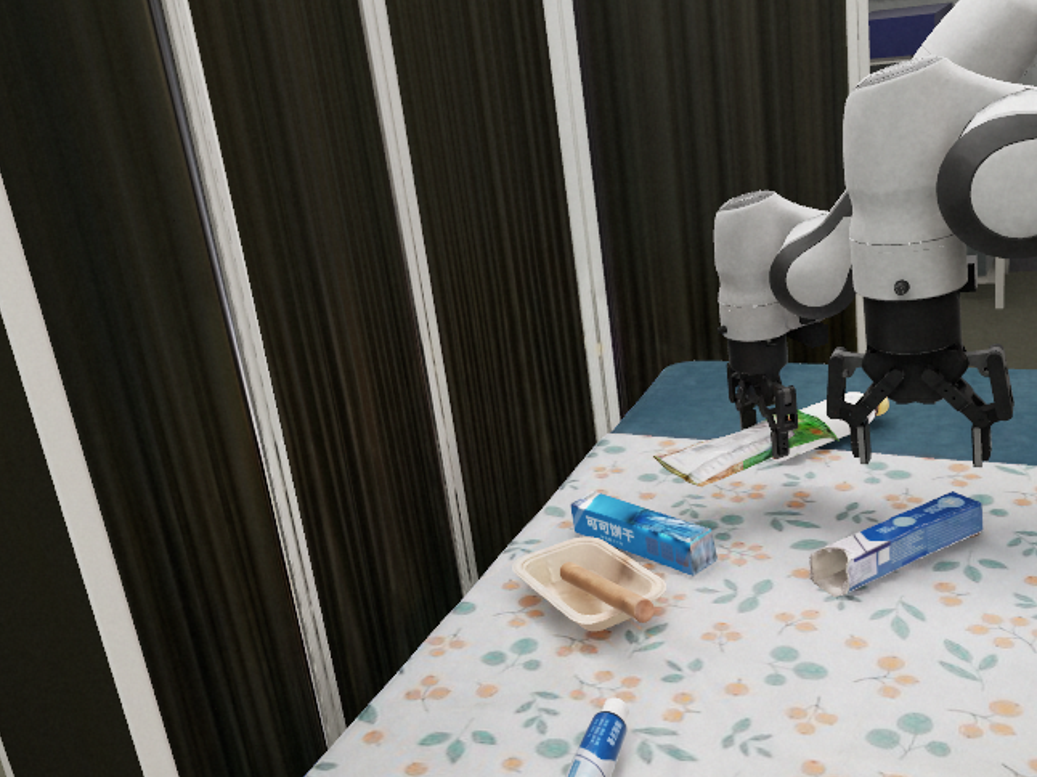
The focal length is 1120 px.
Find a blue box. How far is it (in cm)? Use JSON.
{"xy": [695, 540], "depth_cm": 138.6}
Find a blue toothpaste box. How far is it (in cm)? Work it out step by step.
Location: (906, 530)
Opposite edges: (812, 581), (982, 502)
Span in pixels = √((982 − 812)² + (581 − 502)²) = 187 px
Physical span ≈ 23.3 cm
Distance from the camera = focal length × physical span ÷ span in pixels = 1120 × 23.3 ÷ 187 = 139.6 cm
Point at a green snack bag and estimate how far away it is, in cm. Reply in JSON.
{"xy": [699, 467], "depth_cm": 147.0}
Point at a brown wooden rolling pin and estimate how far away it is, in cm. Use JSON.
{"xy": [583, 581], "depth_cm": 134.1}
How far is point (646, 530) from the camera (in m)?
1.429
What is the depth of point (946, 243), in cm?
86.6
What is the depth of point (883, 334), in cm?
91.2
